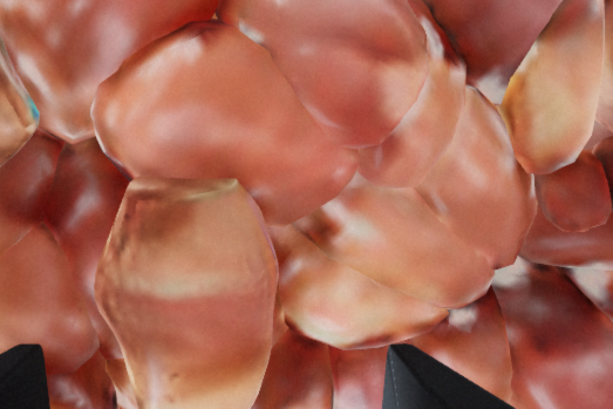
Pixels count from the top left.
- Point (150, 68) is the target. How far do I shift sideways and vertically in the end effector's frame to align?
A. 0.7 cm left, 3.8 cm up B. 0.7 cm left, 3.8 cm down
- A
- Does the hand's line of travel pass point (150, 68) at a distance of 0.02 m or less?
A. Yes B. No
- B
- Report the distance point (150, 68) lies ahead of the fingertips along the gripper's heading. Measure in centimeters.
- 1.1 cm.
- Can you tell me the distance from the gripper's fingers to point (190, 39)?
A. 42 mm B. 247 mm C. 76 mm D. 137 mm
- A
